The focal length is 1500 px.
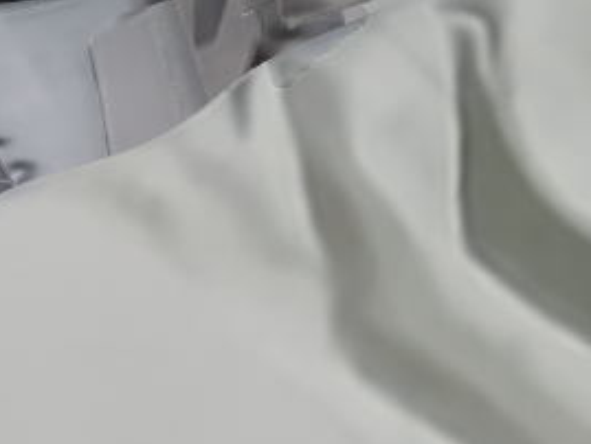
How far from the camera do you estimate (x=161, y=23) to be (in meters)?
0.31

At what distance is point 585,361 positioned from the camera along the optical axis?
195 millimetres

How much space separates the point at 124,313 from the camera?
0.698 feet

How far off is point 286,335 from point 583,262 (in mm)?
42

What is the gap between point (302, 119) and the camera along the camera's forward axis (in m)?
0.21

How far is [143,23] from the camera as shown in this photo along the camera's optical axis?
1.009 feet

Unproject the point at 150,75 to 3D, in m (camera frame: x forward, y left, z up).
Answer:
(0.291, 0.028, 0.028)

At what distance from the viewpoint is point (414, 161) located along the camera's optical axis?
0.21 m

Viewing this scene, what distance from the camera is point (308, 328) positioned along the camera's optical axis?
20.8 centimetres

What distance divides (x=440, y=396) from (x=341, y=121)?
1.65 inches

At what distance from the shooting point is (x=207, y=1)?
26.9 centimetres

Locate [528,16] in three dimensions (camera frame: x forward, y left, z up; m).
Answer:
(0.210, -0.033, 0.029)

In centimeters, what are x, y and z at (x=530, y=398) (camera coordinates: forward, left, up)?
(19.5, -3.0, -2.3)

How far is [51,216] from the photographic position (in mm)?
227

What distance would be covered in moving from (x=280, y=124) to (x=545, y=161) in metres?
0.04
